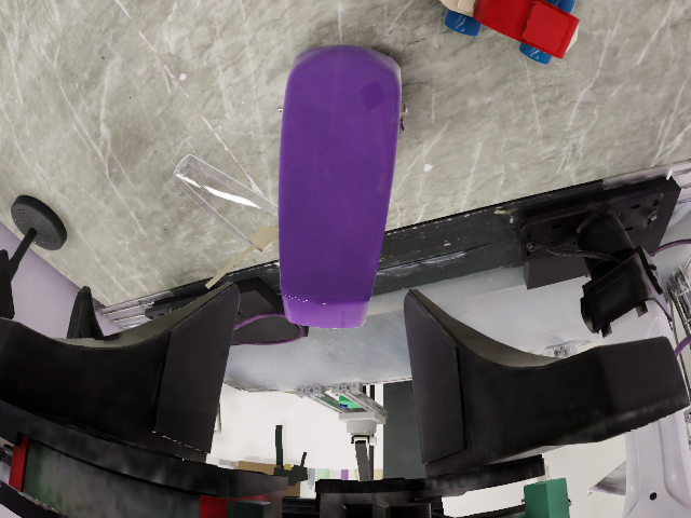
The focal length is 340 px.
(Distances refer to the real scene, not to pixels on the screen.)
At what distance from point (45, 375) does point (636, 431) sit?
0.309 meters

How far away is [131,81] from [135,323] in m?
0.586

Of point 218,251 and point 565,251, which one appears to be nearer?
point 565,251

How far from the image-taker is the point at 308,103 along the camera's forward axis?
19.2 centimetres

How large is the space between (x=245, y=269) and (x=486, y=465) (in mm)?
435

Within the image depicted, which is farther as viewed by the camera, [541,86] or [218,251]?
[218,251]

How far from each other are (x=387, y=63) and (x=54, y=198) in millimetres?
466

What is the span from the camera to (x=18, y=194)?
34.4 centimetres

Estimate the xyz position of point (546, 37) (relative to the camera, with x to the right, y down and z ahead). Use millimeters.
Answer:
(120, -132, 148)

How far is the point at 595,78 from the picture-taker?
0.218 meters

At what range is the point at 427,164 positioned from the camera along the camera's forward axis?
0.317 m

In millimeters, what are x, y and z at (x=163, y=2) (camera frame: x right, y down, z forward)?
(-145, -204, 189)

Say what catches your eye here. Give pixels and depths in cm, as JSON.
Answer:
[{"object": "purple metronome", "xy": [351, 194], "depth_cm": 16.3}, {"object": "red arched toy block", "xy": [545, 17], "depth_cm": 13.8}, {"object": "clear plastic metronome cover", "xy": [245, 207], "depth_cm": 34.8}]

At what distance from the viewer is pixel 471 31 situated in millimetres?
189

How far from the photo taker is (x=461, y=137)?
0.289 meters

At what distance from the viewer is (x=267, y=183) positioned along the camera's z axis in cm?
34.4

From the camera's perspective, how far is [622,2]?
6.13 inches

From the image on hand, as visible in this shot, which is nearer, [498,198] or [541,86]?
[541,86]
